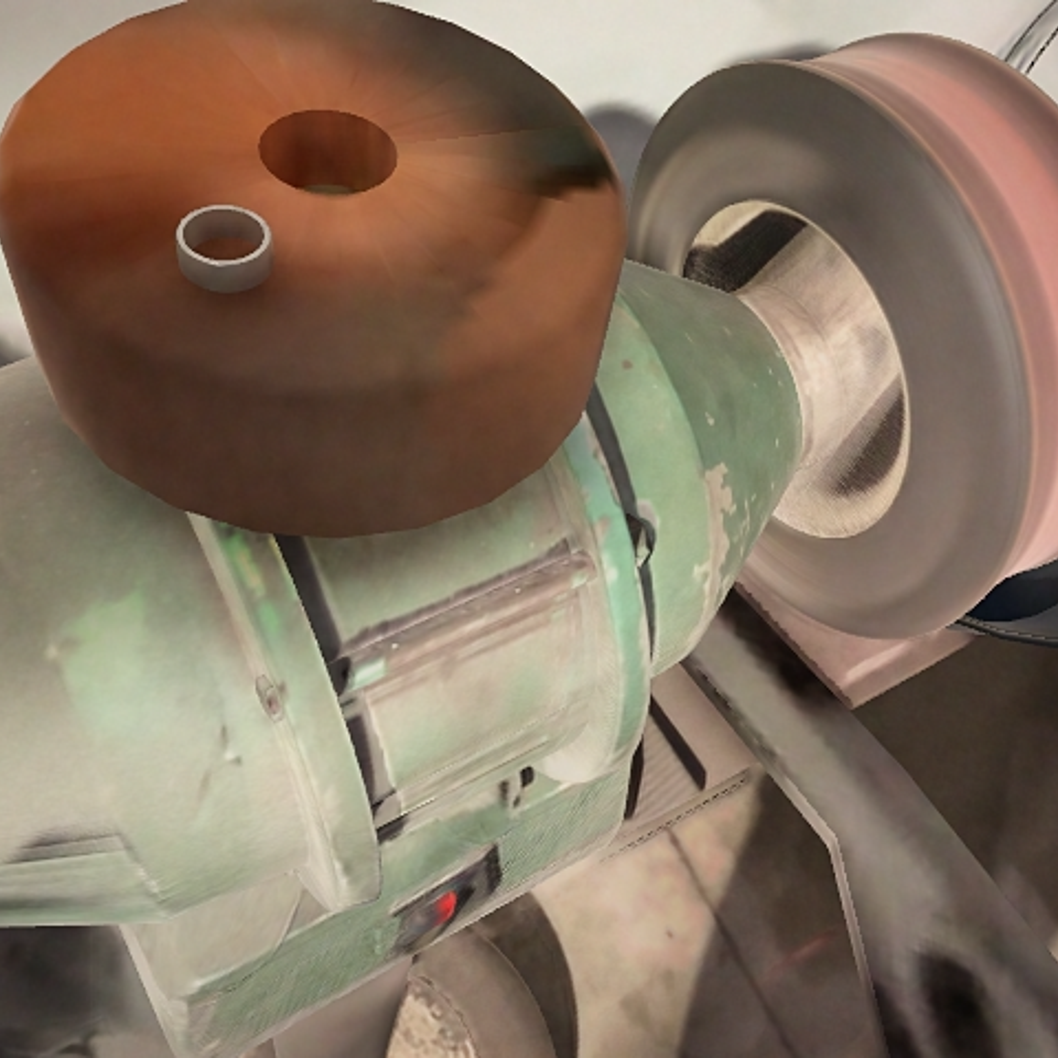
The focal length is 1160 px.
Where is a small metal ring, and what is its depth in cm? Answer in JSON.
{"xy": [212, 272], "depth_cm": 14.7}
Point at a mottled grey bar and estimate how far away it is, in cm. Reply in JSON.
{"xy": [964, 986], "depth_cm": 36.1}
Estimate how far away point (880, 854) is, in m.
0.380
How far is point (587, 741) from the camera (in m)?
0.250
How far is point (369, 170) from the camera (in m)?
0.184
